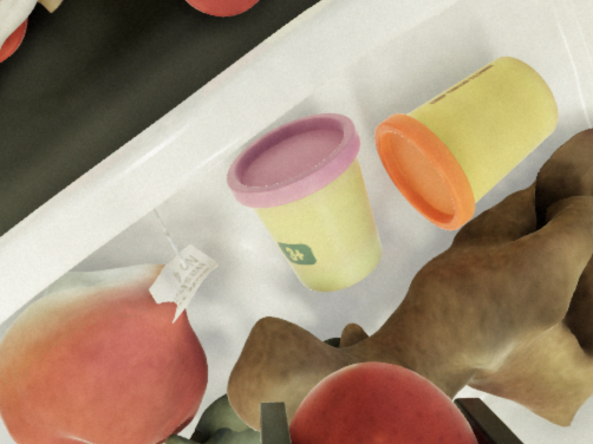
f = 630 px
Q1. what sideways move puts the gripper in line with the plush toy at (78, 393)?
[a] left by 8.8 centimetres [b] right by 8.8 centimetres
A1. [a] left by 8.8 centimetres

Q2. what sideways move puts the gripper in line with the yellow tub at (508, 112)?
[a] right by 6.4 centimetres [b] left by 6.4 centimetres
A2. [a] right by 6.4 centimetres

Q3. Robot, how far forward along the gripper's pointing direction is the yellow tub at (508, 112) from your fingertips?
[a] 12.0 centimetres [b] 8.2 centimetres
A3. [b] 8.2 centimetres

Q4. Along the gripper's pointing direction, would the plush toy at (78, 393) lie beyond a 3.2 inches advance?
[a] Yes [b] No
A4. [b] No

